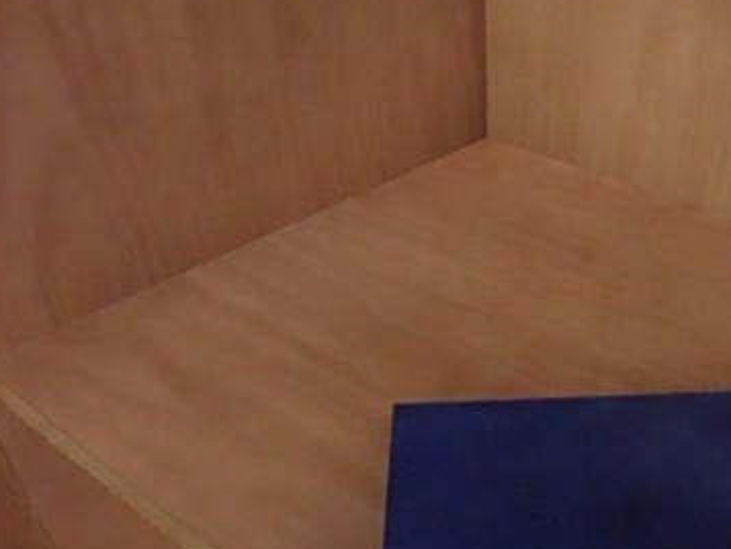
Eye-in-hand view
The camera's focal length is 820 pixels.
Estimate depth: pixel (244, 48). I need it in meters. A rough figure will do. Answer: 0.47 m
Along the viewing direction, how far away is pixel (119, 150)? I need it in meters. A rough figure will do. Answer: 0.44 m
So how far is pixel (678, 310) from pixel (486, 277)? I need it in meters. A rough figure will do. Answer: 0.11 m
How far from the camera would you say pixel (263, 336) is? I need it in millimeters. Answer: 419 mm
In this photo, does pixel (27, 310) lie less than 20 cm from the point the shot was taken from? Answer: no
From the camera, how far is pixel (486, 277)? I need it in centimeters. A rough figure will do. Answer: 45 cm
